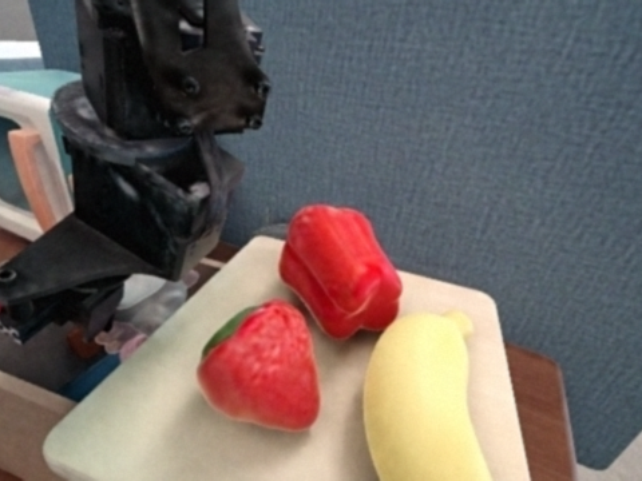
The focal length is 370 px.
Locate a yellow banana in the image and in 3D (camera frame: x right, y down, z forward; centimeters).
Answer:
[431, 393], at (3.2, 4.5, 10.7)

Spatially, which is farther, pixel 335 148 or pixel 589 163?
pixel 335 148

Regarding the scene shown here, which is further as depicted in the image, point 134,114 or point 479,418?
point 479,418

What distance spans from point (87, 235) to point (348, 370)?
11.0 cm

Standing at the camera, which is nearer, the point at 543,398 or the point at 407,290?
the point at 407,290

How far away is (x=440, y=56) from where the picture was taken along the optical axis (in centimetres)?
25.3

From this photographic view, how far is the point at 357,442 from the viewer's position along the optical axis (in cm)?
12.3

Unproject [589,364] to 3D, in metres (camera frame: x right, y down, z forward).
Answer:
(0.223, 0.103, 0.304)

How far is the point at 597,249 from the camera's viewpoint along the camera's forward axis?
0.264m

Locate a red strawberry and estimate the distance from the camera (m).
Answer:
(252,385), 0.104 m

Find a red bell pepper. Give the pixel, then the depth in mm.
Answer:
[340, 302], 145 mm

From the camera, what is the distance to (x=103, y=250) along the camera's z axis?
0.428 feet

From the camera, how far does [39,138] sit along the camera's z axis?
0.288 meters

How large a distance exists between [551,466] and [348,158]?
258 mm

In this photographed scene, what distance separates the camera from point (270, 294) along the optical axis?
0.606 ft

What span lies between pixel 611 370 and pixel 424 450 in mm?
297

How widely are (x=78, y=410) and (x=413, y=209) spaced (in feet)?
0.848

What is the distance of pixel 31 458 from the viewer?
17.4 centimetres

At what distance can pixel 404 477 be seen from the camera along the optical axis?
95 millimetres

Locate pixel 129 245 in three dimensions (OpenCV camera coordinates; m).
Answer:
(-0.069, 0.002, 0.132)
